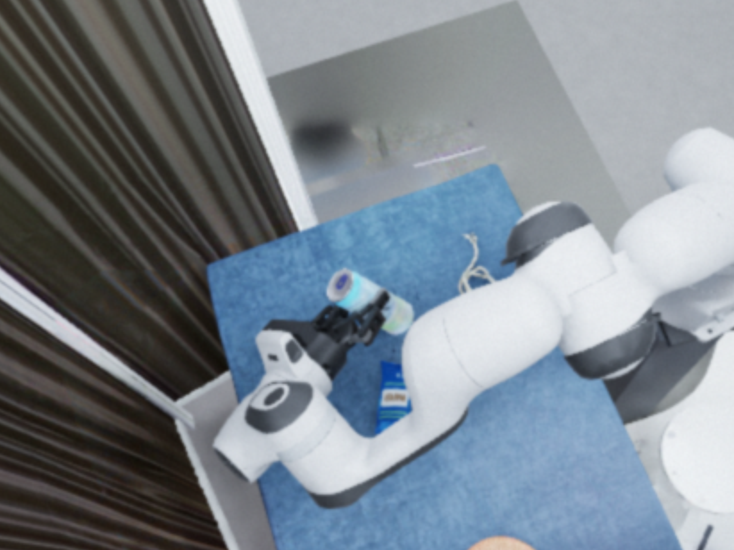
Between the surface at [133, 463] and the light blue drink can at [361, 293], what's closest to the camera?
light blue drink can at [361, 293]
Between the surface at [629, 452] and the surface at [33, 533], what's closest to the camera?
surface at [33, 533]
Between the orange woven coaster at [497, 549] and the surface at [193, 25], what's closest to the camera?
surface at [193, 25]
